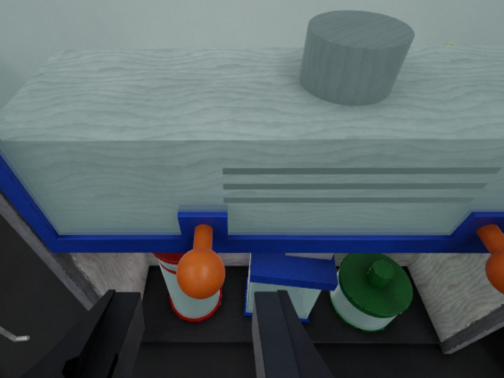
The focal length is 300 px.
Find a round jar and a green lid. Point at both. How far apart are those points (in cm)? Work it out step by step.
Round jar: at (347, 313), depth ≈ 30.7 cm
Green lid: at (383, 289), depth ≈ 29.2 cm
Gap in the image plane ≈ 4.1 cm
Depth gap = 30.7 - 29.2 = 1.5 cm
Total distance = √(gap in the image plane² + depth gap²) = √(4.1² + 1.5²) = 4.4 cm
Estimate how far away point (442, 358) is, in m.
0.301
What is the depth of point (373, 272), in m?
0.286
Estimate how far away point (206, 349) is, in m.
0.310
